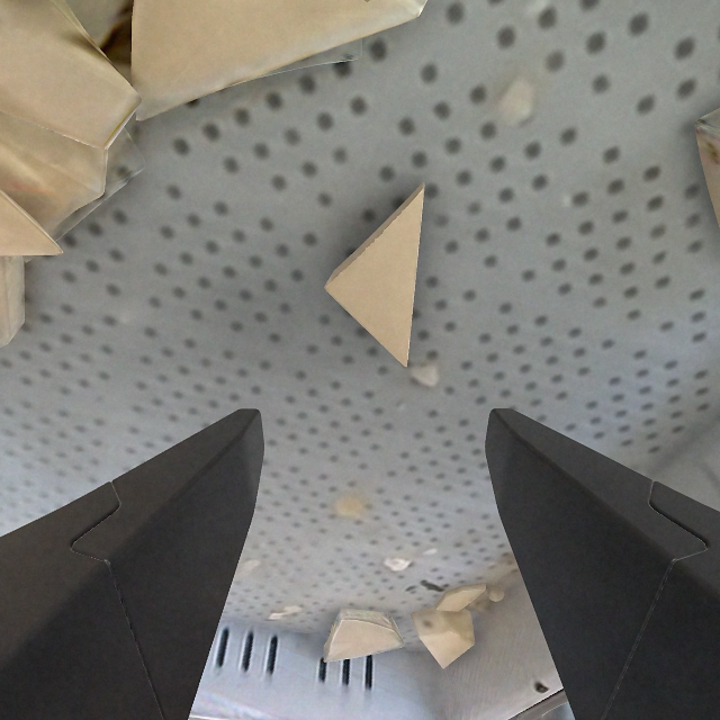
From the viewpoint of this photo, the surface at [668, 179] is 5.9 inches away.
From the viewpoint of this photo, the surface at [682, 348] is 7.4 inches away.
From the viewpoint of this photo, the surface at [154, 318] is 7.2 inches away.
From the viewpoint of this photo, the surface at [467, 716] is 12.4 inches away.
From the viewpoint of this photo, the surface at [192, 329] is 7.3 inches away.
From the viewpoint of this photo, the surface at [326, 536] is 10.6 inches away.
